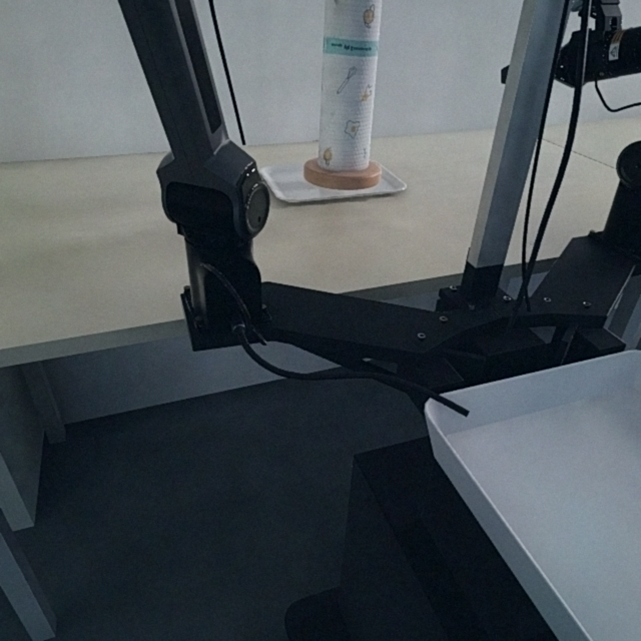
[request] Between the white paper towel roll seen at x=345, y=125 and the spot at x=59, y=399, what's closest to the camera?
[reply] the white paper towel roll seen at x=345, y=125
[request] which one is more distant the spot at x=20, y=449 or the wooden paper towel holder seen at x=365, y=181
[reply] the spot at x=20, y=449
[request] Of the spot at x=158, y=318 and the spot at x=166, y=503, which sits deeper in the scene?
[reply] the spot at x=166, y=503
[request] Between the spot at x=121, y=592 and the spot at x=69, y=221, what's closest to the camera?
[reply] the spot at x=69, y=221
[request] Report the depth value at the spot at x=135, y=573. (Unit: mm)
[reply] 1153 millimeters
